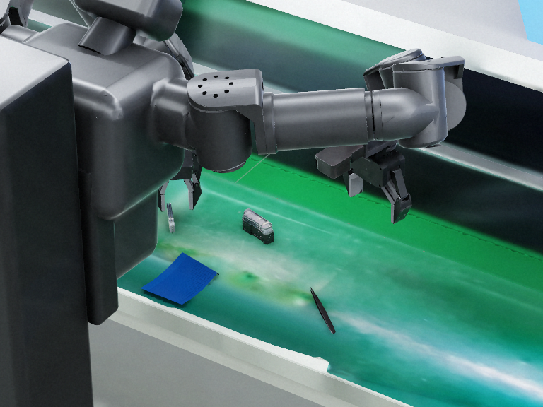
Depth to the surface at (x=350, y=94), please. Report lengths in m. 3.14
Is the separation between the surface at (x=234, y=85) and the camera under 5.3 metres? yes
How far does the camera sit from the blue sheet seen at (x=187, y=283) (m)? 3.71
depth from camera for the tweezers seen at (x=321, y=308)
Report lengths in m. 3.63
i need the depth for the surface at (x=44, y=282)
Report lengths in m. 3.17
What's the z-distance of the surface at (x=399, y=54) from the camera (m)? 3.45
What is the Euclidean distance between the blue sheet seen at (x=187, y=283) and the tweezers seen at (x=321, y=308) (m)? 0.25
